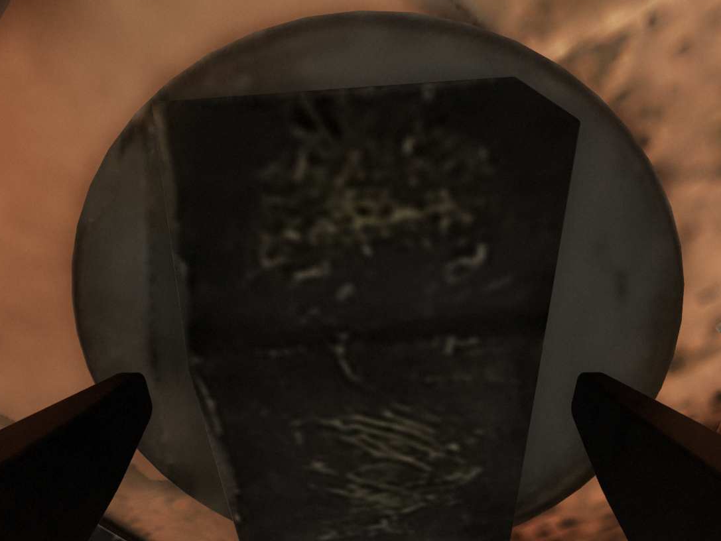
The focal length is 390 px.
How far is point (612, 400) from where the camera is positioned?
0.065m

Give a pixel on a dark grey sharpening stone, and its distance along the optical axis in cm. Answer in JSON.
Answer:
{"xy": [385, 435], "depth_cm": 8.3}

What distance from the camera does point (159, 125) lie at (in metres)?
0.062

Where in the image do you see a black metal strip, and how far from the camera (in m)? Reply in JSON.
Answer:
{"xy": [107, 538], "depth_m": 0.127}

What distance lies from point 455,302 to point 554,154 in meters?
0.029

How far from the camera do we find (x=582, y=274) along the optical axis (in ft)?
0.258

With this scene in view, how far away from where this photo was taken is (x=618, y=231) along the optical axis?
0.075 metres

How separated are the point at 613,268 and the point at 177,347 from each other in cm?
9.5

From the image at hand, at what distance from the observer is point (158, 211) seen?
0.258 ft

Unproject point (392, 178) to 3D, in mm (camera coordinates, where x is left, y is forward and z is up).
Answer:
(-5, 63, 15)

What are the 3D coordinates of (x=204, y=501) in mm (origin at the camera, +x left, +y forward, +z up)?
(43, 109, -63)

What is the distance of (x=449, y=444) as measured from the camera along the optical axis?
0.083 metres

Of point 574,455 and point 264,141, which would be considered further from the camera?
point 574,455

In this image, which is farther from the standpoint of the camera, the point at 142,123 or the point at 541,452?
the point at 541,452

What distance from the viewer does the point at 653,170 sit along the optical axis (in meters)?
0.072

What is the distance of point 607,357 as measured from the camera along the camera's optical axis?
85 mm

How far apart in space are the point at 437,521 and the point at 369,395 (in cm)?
4.0
